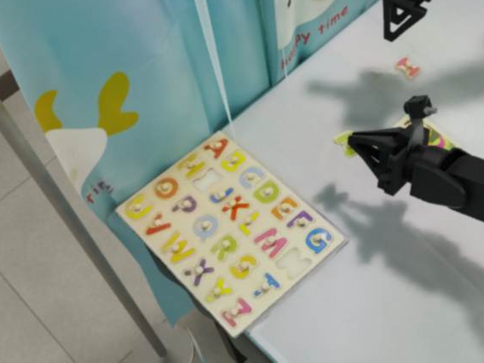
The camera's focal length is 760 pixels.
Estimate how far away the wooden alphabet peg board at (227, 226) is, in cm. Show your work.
True size ≈ 21.8 cm
Edge pixels: (175, 276), (278, 179)
Size in the image = √((278 − 175)² + (276 − 179)²) = 141 px
Distance = focal length × true size ÷ size in the image = 760 × 21.8 ÷ 141 = 117.5 cm
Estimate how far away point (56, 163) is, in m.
2.162
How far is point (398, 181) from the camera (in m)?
1.062
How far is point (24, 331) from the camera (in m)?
1.887
